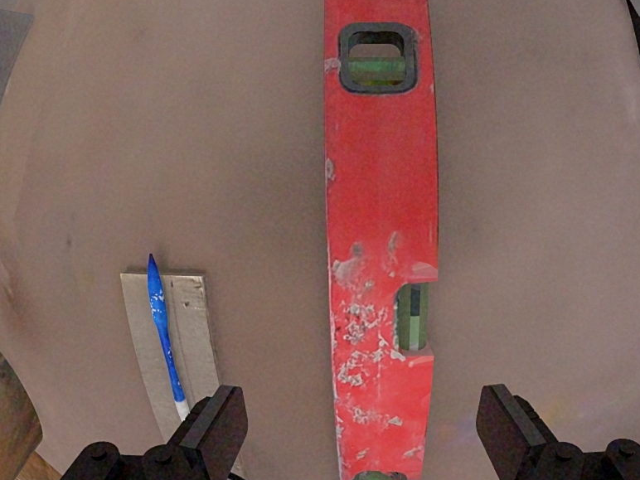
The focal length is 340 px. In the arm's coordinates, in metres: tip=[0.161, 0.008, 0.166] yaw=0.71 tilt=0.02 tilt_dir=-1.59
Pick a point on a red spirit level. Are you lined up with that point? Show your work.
Red spirit level: at (384, 431)
Where the gripper would land: (362, 329)
Offset right in the picture ≈ 0.014 m
Offset up in the picture ≈ -0.076 m
Picture right, in the arm's axes = (cos(yaw), sin(yaw)) = (cos(0.71), sin(0.71)) = (0.758, 0.652)
Picture up, in the arm's axes = (-sin(yaw), cos(yaw)) = (-0.652, 0.758)
Move = offset right · picture right + offset up · picture up = 0.014 · (0.758, 0.652) + (-0.076) · (-0.652, 0.758) = (0.060, -0.048) m
Target = tip + move = (0.161, 0.008) + (0.060, -0.048) = (0.221, -0.040) m
Distance to move = √(0.060² + (-0.048)²) = 0.077 m
Lined up (within 0.02 m)? 0.077 ≥ 0.02, so no
